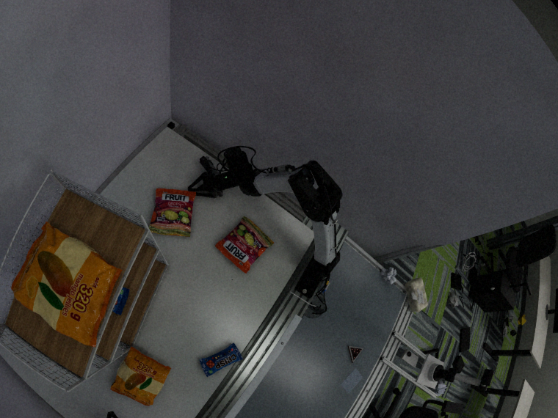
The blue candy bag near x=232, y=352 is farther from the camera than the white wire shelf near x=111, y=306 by 0.379 m.
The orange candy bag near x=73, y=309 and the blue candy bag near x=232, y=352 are 0.572 m apart.
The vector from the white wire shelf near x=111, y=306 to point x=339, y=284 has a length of 0.785 m.
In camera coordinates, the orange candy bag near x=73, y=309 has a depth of 0.268 m.
